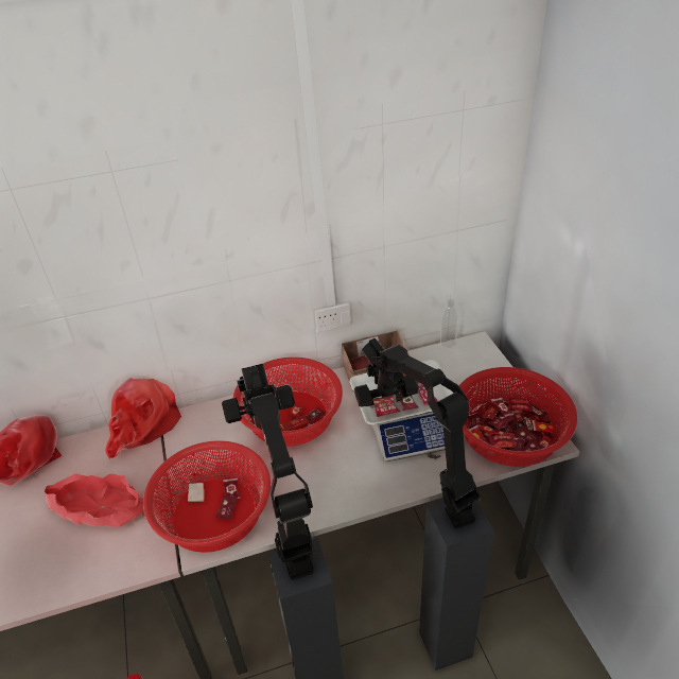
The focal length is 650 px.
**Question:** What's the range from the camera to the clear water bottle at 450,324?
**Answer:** Depth: 226 cm.

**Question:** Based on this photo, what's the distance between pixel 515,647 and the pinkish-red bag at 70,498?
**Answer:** About 157 cm.

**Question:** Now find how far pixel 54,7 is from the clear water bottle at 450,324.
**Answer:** I get 148 cm.

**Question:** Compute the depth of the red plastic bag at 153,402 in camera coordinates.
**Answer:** 206 cm or so.

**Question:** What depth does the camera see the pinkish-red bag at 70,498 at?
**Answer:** Its depth is about 191 cm.

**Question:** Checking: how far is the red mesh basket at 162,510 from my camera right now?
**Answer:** Roughly 182 cm.

